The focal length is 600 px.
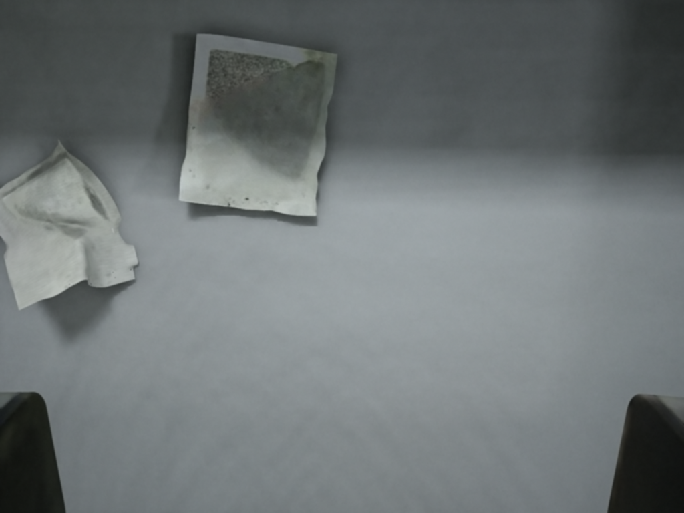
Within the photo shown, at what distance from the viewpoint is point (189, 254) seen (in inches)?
11.87

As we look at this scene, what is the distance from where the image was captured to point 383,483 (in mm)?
333

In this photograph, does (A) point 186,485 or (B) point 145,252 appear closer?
(B) point 145,252

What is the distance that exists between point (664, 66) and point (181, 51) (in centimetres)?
22.2

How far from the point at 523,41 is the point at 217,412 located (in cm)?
24.1

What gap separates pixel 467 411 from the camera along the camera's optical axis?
32.0cm

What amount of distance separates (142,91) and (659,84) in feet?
0.788

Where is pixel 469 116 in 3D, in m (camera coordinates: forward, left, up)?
(0.281, -0.060, 0.066)

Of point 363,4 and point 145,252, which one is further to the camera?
point 145,252

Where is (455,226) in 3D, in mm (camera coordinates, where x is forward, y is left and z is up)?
(295, -56, 15)

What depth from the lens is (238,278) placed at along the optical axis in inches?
11.97

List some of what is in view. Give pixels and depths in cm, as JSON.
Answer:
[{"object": "white tea bag", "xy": [41, 204], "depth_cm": 28.3}]

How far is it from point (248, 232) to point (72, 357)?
0.118 meters

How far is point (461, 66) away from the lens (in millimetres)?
276

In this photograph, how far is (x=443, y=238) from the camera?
0.973 feet

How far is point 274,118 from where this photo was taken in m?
0.277

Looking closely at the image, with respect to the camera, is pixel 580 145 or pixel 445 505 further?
pixel 445 505

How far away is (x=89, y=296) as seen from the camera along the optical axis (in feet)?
1.012
